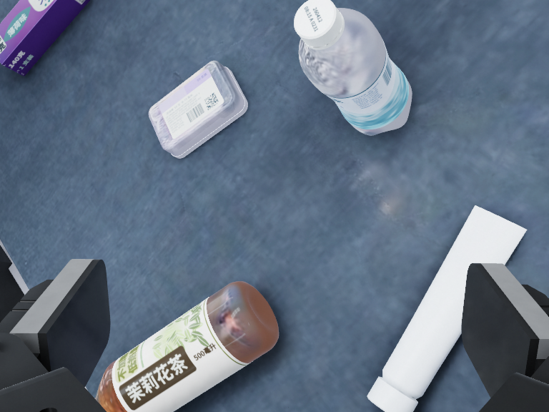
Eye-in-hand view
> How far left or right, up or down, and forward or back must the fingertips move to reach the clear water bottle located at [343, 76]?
42 mm right / 19 mm up / 300 mm forward
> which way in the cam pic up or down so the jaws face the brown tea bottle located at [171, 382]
down
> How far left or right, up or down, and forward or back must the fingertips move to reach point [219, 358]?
51 mm left / 207 mm down / 298 mm forward
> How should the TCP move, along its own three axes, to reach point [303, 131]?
19 mm right / 46 mm down / 435 mm forward
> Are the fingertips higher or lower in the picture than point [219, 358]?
higher
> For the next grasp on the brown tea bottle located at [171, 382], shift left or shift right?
left
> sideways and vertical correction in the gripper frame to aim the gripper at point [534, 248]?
192 mm right / 109 mm down
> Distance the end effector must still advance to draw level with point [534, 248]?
299 mm
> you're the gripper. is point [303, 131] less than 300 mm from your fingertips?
nope
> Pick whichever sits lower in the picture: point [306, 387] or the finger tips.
point [306, 387]
